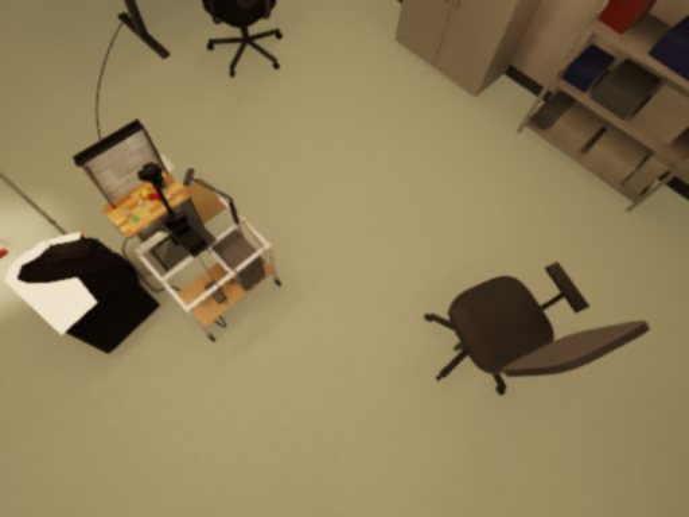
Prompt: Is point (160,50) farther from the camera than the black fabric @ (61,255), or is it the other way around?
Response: point (160,50)

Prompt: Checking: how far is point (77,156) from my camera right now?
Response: 197cm

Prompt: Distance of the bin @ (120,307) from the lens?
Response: 232cm

